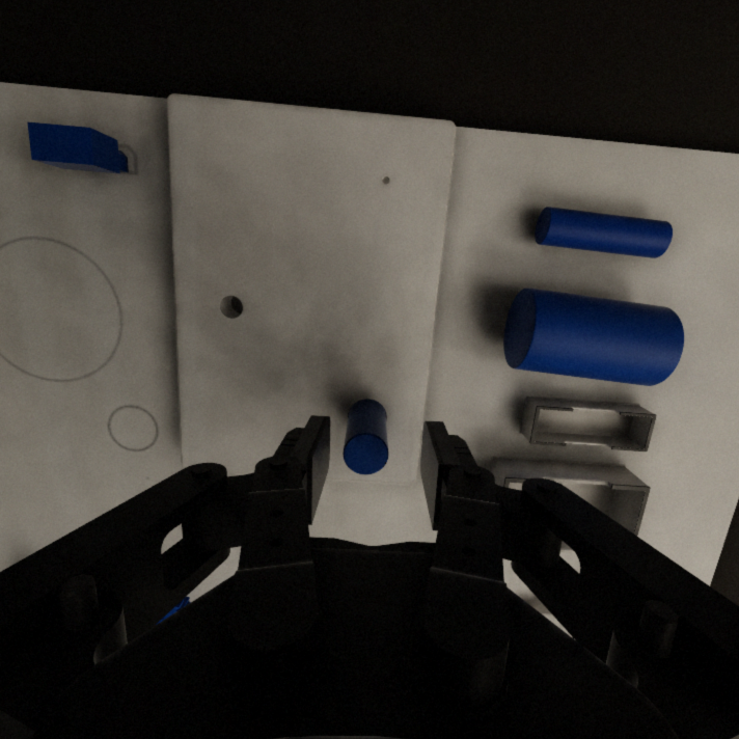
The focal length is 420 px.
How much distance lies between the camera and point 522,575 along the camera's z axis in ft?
0.36

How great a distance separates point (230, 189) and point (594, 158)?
5.73 inches

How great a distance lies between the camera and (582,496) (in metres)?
0.21

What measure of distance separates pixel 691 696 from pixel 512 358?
0.401ft

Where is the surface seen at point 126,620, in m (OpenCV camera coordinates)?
(-0.048, 0.050, 0.086)

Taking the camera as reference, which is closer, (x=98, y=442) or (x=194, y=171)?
(x=194, y=171)

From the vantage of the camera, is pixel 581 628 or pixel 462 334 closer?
pixel 581 628

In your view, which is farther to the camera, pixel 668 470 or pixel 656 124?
pixel 668 470

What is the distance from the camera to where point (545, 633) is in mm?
67

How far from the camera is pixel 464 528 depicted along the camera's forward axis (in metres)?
0.08

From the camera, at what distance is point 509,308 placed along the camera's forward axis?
0.608ft

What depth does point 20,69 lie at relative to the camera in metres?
0.17

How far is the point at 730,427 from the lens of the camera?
199mm

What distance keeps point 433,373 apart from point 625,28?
0.16 meters

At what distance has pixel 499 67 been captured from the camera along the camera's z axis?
0.549ft

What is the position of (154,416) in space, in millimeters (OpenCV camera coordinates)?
(-100, 22, 200)

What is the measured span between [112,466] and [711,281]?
0.944 ft
